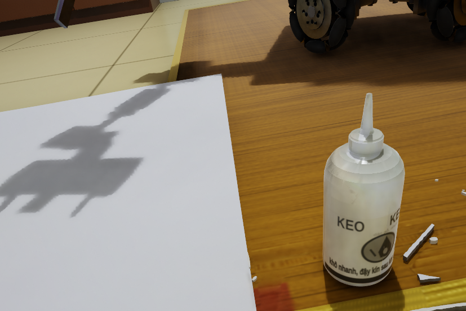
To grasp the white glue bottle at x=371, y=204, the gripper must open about 51 millimeters.
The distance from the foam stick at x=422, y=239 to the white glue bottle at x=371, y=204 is 99 millimeters.
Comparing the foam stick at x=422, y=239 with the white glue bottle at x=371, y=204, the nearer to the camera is the white glue bottle.
